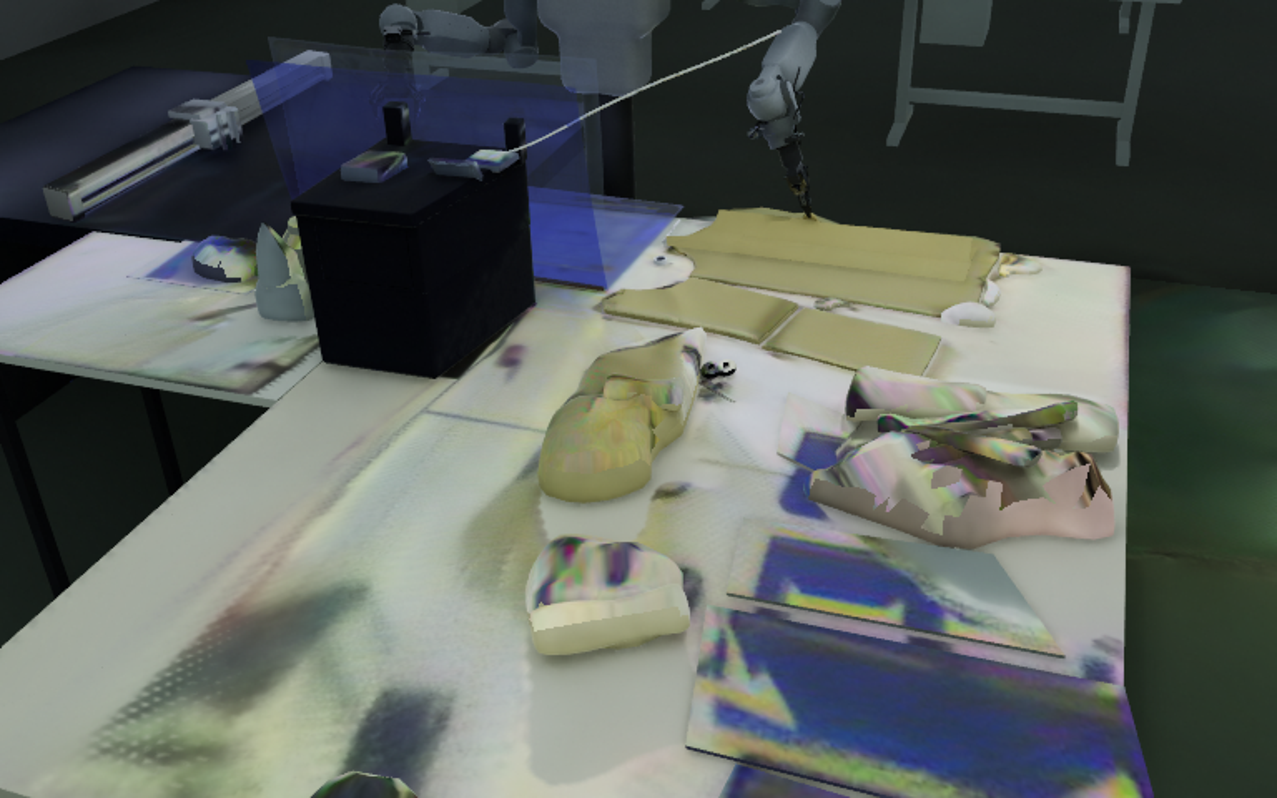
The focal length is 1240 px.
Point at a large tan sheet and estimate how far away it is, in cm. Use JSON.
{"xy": [893, 245], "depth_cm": 284.8}
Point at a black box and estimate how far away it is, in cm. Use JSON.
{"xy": [369, 230], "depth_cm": 227.6}
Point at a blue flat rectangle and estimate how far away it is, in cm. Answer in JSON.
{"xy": [803, 719], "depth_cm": 162.1}
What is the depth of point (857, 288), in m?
2.688
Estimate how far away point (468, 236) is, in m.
2.390
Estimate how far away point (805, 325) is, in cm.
254.8
